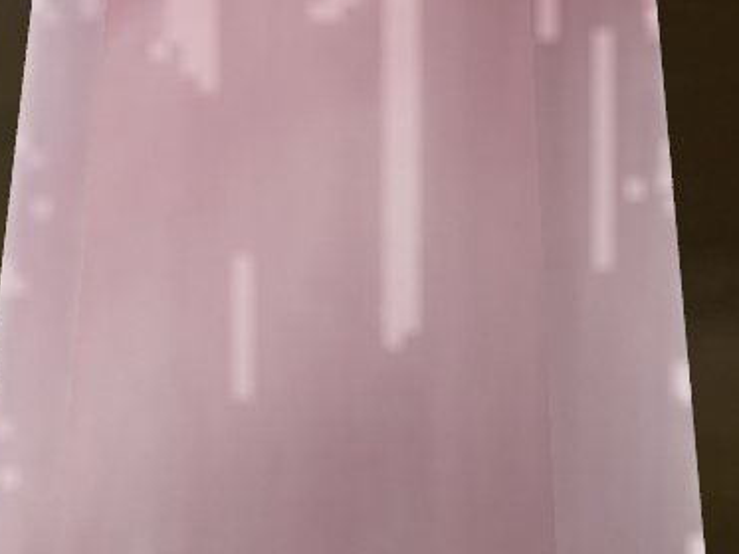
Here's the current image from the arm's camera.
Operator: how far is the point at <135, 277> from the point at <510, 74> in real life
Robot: 2.3 centimetres
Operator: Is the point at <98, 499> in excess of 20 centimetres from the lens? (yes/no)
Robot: no
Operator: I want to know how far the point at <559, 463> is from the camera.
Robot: 10.1 centimetres
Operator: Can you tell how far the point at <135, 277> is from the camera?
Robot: 10.6 centimetres
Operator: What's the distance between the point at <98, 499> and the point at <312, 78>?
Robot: 2.5 centimetres
